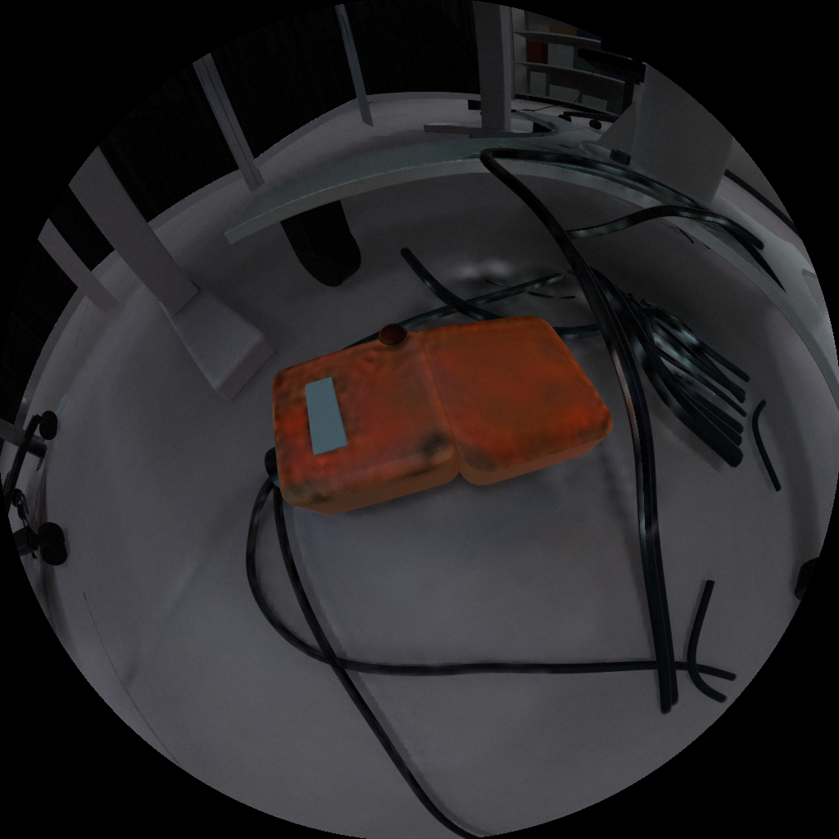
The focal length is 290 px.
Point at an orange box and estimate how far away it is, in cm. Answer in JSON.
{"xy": [455, 405], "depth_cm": 13.0}
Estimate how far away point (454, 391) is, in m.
0.133
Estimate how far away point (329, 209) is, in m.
0.204
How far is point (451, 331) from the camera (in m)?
0.151
